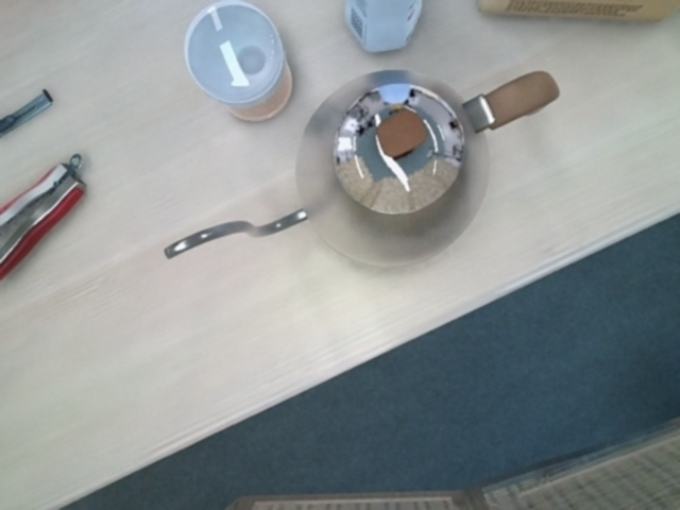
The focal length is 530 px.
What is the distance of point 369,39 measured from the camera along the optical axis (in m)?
0.43

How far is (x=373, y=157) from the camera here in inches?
11.91

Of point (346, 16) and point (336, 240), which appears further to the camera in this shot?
point (346, 16)

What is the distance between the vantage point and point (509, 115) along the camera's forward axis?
1.053 ft

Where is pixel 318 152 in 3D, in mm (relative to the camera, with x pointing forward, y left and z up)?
(335, 14, 65)

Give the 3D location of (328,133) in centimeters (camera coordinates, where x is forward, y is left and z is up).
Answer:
(32.5, 0.7, 7.5)

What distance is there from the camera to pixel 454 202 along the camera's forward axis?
0.33m

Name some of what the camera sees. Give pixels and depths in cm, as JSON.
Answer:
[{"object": "silver kettle lid", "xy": [415, 126], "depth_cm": 27.4}, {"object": "silver gooseneck kettle", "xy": [419, 241], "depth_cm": 35.1}]

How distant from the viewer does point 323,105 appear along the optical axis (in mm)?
366

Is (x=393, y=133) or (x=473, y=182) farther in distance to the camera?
(x=473, y=182)

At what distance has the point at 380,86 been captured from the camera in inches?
12.49

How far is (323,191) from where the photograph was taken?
1.108 ft

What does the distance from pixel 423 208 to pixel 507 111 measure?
0.259ft

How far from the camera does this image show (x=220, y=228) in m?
0.31

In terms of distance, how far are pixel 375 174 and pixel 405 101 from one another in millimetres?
46

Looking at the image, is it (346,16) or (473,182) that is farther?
(346,16)

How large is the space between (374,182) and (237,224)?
0.09 meters

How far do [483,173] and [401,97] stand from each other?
0.279ft
